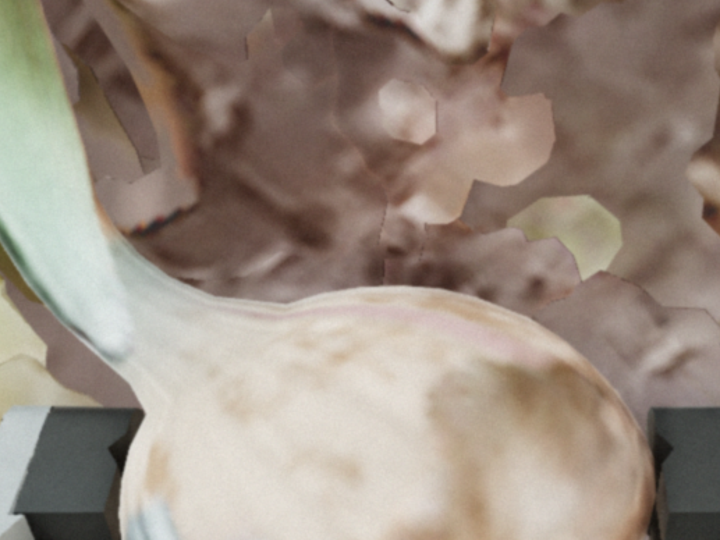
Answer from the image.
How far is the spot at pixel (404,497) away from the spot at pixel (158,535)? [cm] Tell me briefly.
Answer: Close to 2.6 centimeters.
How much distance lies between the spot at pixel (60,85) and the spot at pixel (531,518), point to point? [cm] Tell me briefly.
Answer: Close to 6.5 centimeters.
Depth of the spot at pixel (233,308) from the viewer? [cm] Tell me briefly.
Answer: Roughly 12.8 centimeters from the viewpoint.
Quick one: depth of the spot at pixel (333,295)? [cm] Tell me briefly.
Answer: The depth is 12.9 centimeters.
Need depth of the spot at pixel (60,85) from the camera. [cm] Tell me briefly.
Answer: 12.7 centimeters from the camera.
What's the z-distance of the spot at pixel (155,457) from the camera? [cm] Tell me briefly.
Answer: Maybe 11.9 centimeters.
